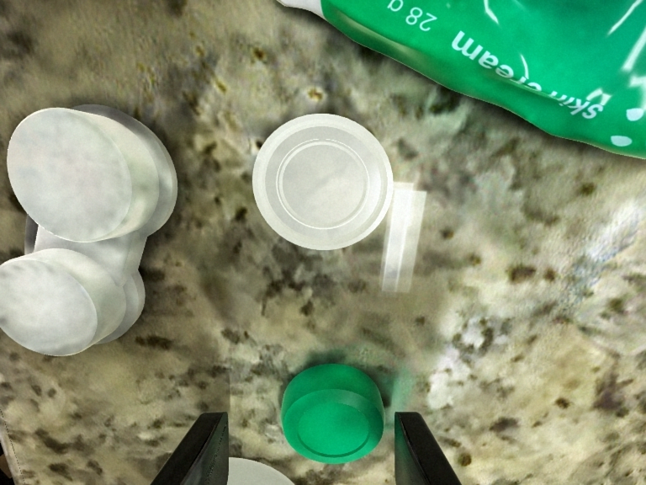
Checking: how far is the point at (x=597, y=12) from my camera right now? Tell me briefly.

Looks like 4.1 cm.

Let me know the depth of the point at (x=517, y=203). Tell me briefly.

The point at (x=517, y=203) sits about 6.6 cm away.

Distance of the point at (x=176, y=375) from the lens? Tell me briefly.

Estimated at 8.0 cm.

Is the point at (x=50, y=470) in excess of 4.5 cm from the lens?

Yes.

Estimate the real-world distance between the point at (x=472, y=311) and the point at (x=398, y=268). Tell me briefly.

About 2.7 cm, straight-line.

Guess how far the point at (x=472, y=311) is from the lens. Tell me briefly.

Estimated at 7.4 cm.

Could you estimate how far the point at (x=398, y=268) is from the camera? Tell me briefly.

It's about 7.0 cm away.

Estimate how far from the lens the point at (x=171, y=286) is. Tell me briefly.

Roughly 7.2 cm.

